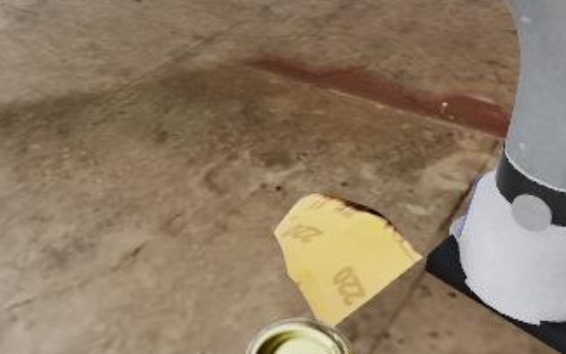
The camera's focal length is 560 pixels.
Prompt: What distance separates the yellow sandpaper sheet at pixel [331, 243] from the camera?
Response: 54.5 centimeters from the camera.

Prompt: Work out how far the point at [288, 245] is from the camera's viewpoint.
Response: 57.3 centimeters or so.

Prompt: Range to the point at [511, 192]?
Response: It's roughly 46.9 centimeters from the lens.

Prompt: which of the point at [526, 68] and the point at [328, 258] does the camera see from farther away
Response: The more distant is the point at [328, 258].

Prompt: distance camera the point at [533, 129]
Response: Close to 42.8 centimeters.

